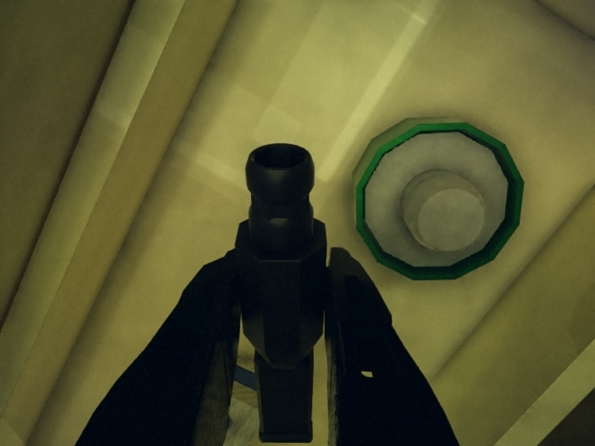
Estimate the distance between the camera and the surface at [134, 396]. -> about 7.0 cm
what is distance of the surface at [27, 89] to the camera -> about 10.6 cm
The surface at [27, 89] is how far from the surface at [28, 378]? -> about 13.7 cm
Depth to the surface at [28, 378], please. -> about 18.8 cm
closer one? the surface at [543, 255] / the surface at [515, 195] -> the surface at [515, 195]
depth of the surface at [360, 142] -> about 19.6 cm
